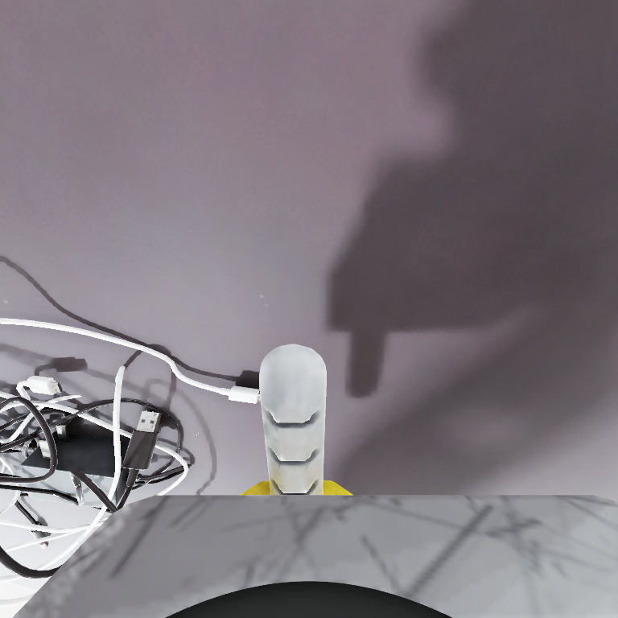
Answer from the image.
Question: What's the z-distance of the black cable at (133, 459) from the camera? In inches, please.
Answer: 6.7 inches

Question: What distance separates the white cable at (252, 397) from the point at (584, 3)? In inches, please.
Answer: 8.9 inches

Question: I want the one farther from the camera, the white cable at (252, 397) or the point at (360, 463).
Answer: the point at (360, 463)

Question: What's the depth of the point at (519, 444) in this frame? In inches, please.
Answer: 7.9 inches

